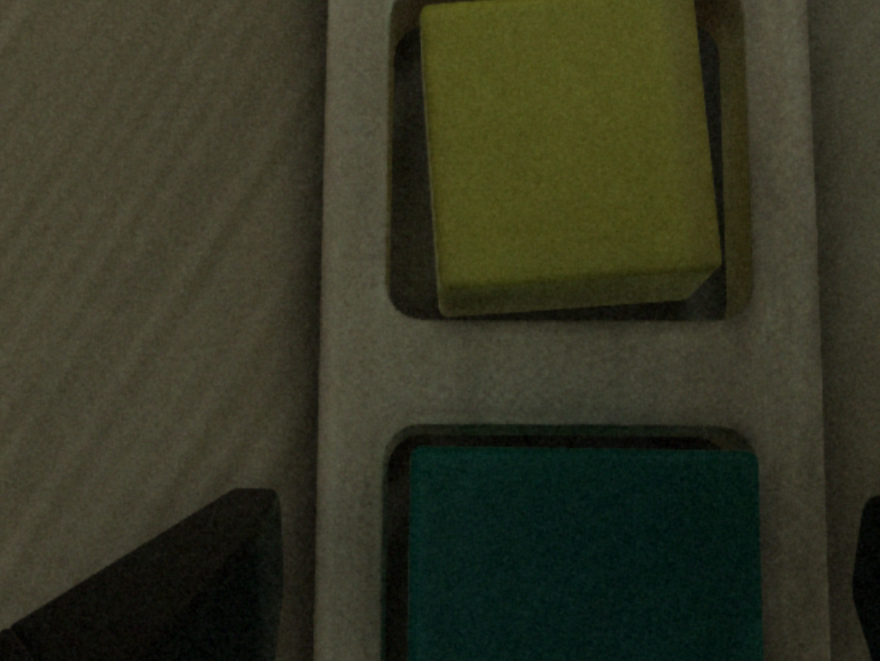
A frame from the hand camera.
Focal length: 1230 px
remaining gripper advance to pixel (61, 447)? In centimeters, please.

Still 3.6 cm.

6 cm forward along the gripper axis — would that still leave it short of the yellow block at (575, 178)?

no

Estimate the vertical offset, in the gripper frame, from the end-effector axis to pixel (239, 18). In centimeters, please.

Go 4.0 cm up.

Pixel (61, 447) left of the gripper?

yes

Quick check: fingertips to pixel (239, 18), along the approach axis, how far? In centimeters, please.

6.3 cm more.

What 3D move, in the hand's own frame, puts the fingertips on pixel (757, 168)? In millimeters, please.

Move 23 mm to the right, 26 mm up and 38 mm forward.

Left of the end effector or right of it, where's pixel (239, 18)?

Confirmed: left.

